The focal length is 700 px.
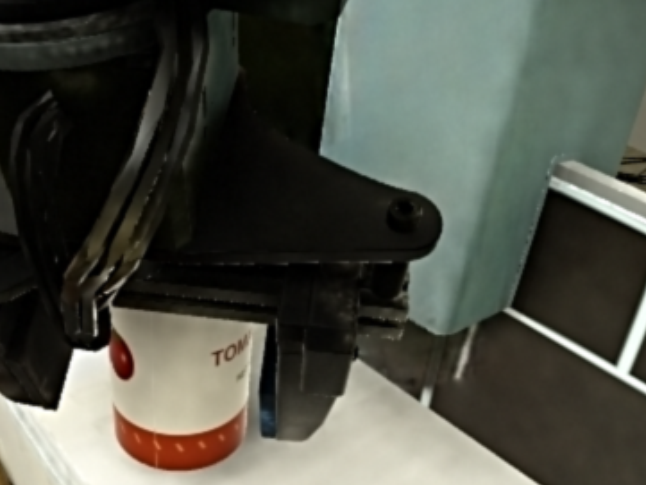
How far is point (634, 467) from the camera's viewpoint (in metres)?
0.174

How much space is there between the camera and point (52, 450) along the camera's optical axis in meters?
0.203

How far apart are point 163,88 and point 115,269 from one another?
17 millimetres

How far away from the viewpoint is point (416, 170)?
6.69 inches

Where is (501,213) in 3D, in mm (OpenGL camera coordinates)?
(44, 7, -167)

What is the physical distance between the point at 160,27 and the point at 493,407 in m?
0.179

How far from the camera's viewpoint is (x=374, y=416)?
225 mm

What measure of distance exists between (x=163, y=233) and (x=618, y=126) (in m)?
0.149

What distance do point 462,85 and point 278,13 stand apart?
0.326 feet

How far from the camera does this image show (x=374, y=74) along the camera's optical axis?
0.172 metres

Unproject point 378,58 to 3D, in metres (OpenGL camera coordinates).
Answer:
(0.013, 0.046, -0.170)

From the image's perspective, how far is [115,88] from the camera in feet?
0.258

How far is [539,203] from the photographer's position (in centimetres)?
17.9

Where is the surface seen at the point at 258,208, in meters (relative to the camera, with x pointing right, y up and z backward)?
(-0.010, 0.005, -0.109)

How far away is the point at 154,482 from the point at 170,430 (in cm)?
1.8

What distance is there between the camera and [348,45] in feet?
0.580

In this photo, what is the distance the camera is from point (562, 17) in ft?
0.483

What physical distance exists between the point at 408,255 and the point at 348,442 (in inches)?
4.77
